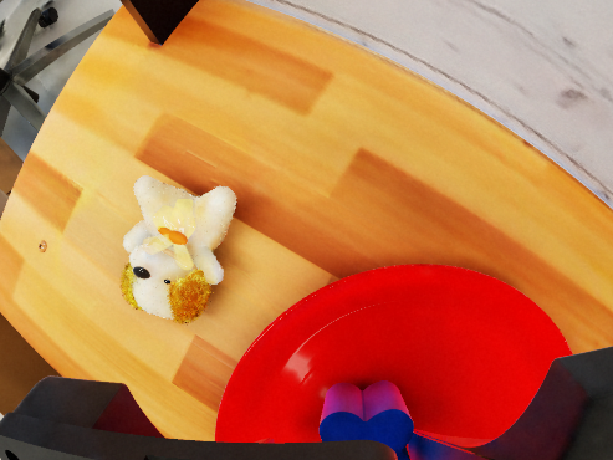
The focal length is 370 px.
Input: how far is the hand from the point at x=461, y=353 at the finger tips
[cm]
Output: The Euclidean distance from the gripper fingertips to the point at x=461, y=353 is 7.0cm.
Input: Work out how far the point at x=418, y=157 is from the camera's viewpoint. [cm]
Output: From the lens, the point at x=418, y=157 is about 17.1cm away.
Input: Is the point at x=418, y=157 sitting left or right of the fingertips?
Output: For alignment with the point at x=418, y=157, the direction of travel is right.
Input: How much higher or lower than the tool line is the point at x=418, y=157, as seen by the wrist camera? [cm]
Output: To bring the jaws onto the point at x=418, y=157 vertically in the wrist view, the gripper should travel 11.1cm up.
